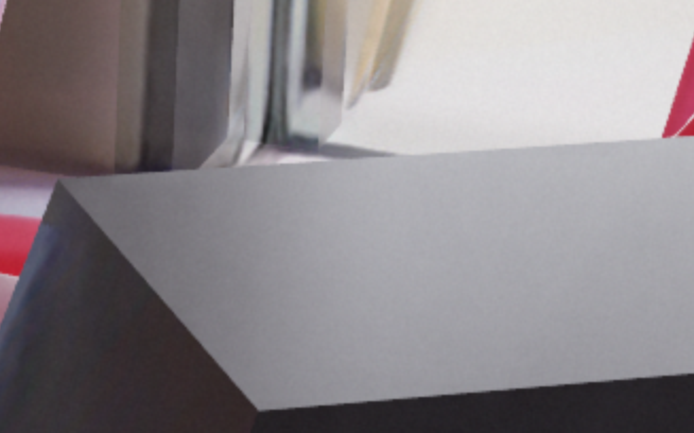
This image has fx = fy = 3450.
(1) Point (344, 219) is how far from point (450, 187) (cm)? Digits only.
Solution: 1.5
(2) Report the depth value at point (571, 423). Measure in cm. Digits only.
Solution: 31.7
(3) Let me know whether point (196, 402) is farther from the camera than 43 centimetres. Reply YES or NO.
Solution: NO
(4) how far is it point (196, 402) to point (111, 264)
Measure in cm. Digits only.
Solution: 3.0
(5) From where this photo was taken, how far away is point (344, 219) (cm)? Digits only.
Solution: 35.5
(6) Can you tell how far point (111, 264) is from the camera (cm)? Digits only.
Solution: 34.8
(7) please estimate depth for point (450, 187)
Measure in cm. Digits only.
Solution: 36.4
